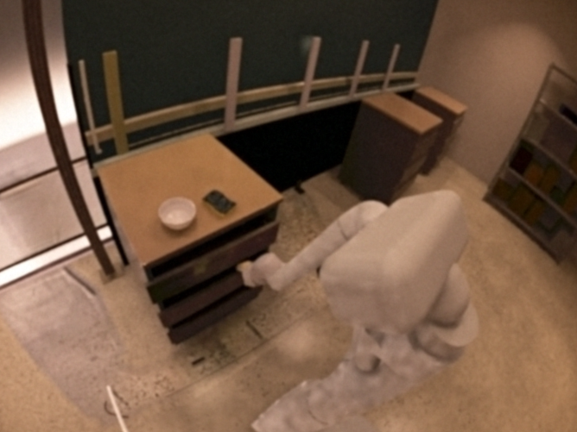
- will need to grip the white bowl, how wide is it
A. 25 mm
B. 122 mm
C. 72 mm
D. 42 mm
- B. 122 mm
